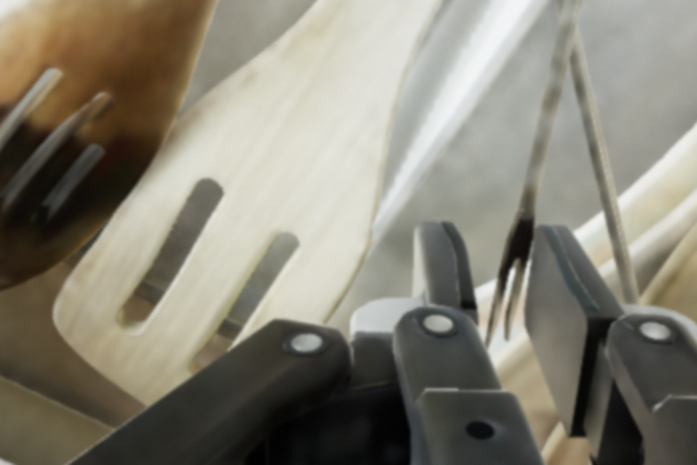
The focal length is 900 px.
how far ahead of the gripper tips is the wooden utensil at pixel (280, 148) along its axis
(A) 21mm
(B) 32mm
(B)
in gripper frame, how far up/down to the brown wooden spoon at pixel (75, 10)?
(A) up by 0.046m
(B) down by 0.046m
(A)
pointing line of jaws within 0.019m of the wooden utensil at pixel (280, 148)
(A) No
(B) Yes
(A)
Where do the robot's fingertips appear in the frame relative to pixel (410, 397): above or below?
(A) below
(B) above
(B)
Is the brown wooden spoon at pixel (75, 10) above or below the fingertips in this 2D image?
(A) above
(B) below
(A)
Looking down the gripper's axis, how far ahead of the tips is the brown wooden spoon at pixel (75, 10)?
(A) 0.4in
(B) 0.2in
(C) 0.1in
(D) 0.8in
(D)
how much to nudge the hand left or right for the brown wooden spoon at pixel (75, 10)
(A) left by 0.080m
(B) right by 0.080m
(A)
